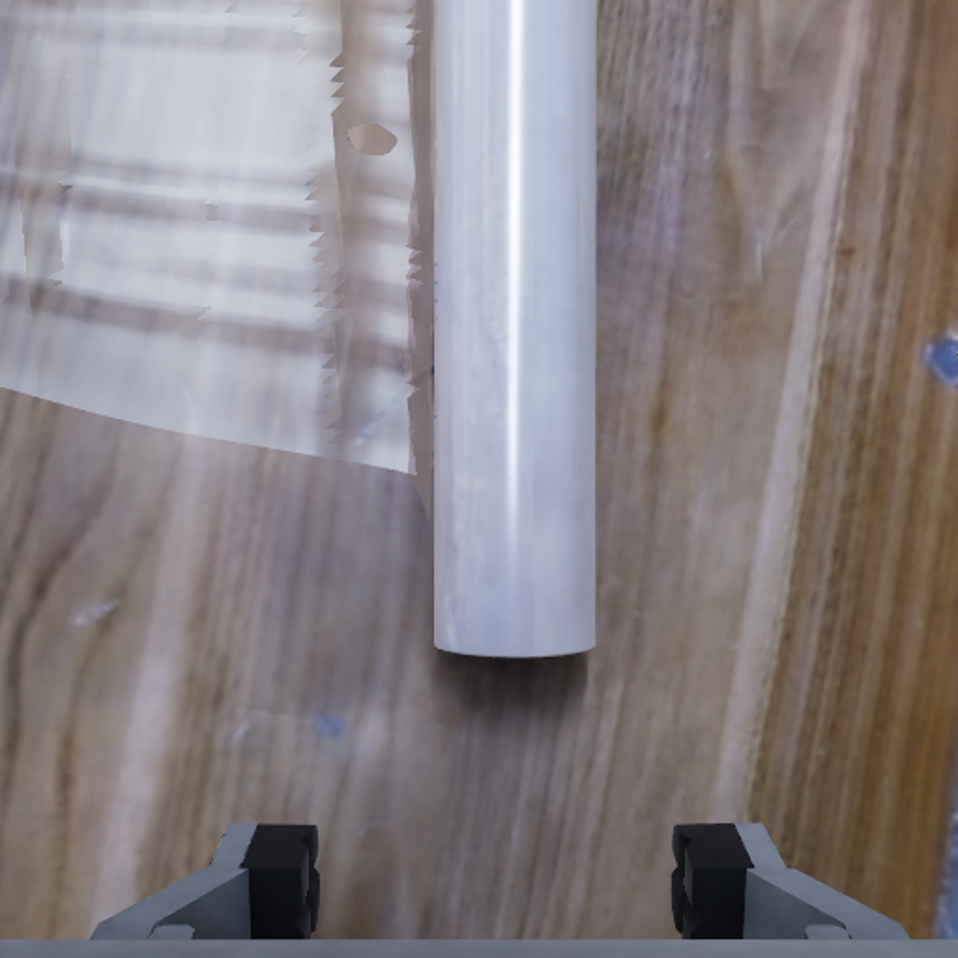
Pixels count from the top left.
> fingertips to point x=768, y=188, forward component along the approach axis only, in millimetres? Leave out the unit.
177
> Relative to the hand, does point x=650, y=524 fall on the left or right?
right
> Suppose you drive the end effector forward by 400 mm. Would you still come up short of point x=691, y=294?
no
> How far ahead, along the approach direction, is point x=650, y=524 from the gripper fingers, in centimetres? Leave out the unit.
15.3
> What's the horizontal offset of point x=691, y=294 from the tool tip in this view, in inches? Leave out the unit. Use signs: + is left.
-2.4
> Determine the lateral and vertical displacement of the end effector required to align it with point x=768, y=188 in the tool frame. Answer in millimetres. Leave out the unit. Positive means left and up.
[-86, 125]
